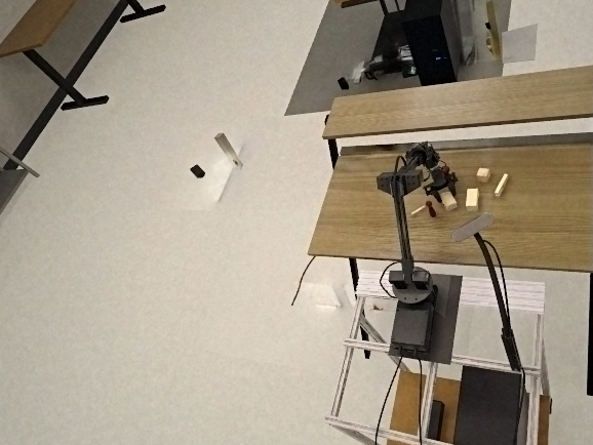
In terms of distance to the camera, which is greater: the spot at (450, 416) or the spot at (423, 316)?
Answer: spot at (450, 416)
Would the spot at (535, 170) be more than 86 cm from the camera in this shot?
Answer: yes
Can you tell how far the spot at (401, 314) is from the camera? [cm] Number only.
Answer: 123
